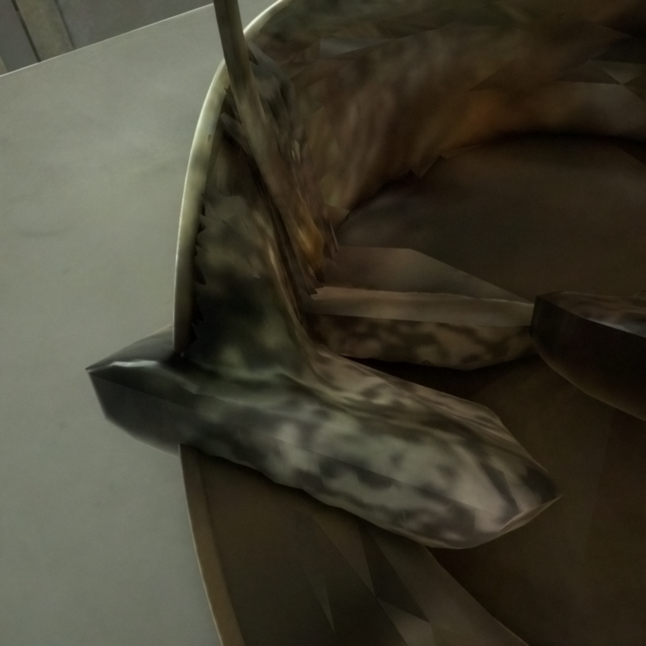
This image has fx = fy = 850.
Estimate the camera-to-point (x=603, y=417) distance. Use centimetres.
29.4cm from the camera.
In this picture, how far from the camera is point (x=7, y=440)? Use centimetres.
Depth: 32.1cm.
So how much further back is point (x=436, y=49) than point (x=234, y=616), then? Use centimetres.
I'd say 15.7cm.
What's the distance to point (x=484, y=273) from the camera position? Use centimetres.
Depth: 34.0cm.
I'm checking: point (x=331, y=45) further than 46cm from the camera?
no
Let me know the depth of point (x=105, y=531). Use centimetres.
Approximately 29.3cm.
